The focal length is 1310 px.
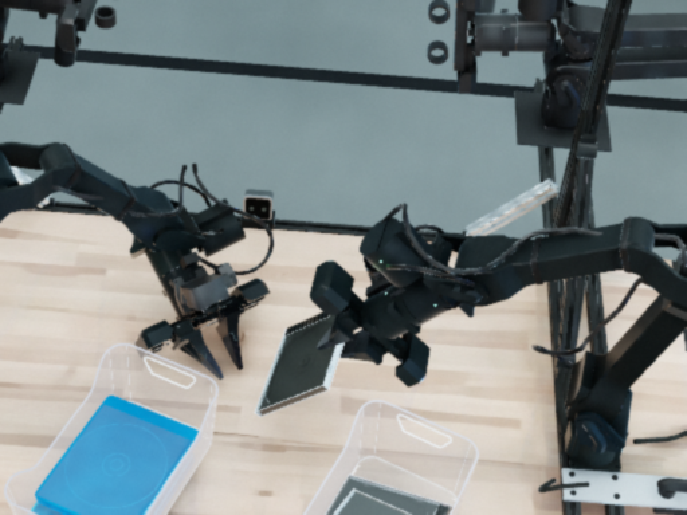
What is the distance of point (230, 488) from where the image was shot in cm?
163.7

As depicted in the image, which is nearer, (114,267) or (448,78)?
(114,267)

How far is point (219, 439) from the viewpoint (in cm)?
168.6

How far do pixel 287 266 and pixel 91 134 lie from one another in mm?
1391

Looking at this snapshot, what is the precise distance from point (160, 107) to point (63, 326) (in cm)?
150.3

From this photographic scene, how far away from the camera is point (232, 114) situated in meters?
3.222

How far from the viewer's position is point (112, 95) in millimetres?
3243

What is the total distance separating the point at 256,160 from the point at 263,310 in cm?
132.4

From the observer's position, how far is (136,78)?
3.292 metres

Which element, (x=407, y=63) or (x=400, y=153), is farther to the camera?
(x=407, y=63)

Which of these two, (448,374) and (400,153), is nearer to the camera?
(448,374)

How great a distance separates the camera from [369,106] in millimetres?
3272

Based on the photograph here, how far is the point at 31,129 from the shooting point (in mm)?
3145

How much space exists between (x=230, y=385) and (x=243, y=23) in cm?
189.8

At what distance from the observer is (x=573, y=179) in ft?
5.740

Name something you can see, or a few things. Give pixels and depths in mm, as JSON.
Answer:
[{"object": "clear plastic bin", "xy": [434, 478], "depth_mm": 1650}, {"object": "black jewel case", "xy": [287, 382], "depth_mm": 1632}]

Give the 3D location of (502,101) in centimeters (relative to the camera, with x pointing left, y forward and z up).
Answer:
(-40.2, 331.5, 39.5)

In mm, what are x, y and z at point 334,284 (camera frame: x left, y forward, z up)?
(10, 1539, -32)
